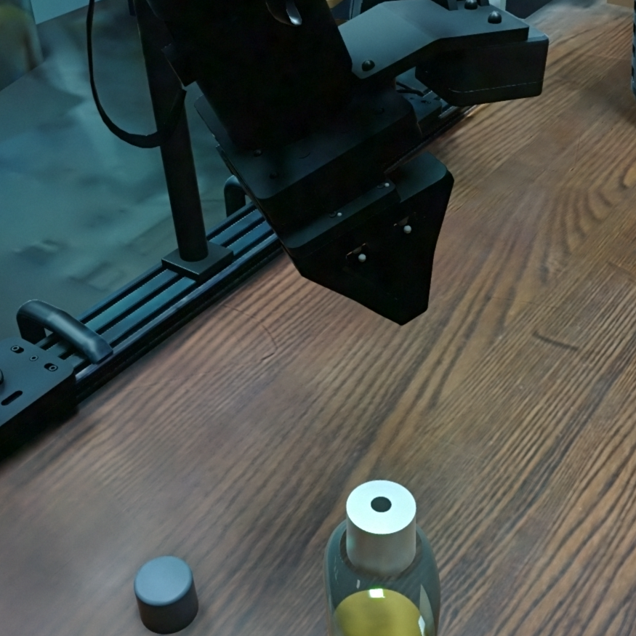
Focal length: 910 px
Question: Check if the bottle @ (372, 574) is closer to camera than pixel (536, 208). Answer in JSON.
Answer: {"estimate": true}

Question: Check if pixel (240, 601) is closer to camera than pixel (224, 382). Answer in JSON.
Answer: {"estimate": true}

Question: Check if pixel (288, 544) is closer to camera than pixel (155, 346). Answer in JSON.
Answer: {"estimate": true}

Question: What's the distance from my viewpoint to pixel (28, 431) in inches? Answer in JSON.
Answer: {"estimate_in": 24.0}

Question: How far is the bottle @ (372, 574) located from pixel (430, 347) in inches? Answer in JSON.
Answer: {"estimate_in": 13.3}

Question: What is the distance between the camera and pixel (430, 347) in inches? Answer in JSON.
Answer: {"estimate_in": 26.4}

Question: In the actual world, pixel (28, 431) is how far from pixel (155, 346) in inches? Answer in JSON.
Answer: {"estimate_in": 4.6}

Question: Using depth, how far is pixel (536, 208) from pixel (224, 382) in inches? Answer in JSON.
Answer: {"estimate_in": 13.8}

